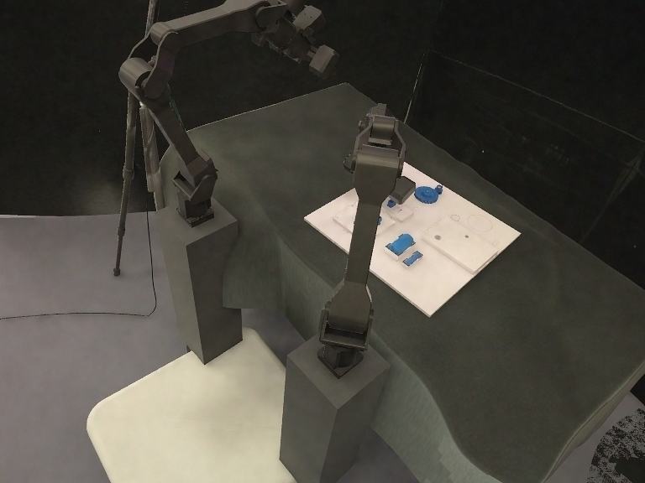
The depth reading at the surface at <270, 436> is 1.3 metres.
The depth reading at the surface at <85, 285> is 1.9 metres.
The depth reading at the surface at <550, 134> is 1.6 metres.
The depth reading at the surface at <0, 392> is 1.6 metres.
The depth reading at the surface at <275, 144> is 1.4 metres.
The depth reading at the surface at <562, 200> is 1.7 metres.
